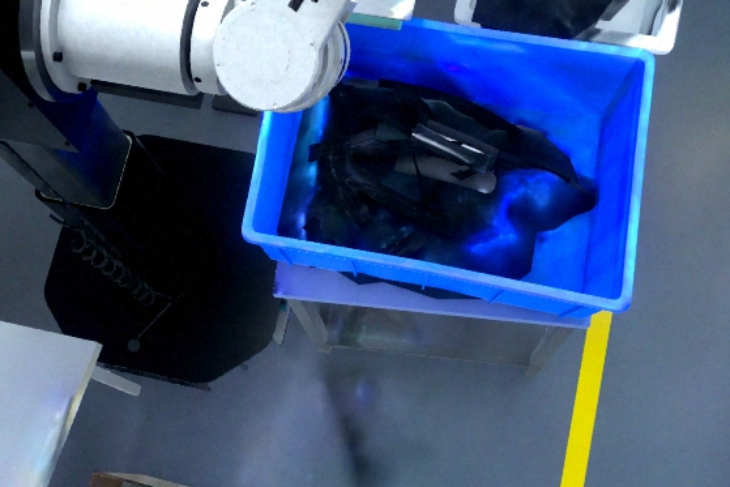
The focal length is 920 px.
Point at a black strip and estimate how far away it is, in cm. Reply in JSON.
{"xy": [449, 152], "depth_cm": 146.2}
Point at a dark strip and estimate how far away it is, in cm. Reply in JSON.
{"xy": [451, 133], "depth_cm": 147.6}
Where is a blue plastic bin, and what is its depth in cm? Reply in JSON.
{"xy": [536, 77], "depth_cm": 148.3}
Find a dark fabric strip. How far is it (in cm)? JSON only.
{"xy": [479, 183], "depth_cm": 146.6}
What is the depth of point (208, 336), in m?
1.95
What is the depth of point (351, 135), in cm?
151.2
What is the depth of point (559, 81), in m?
1.48
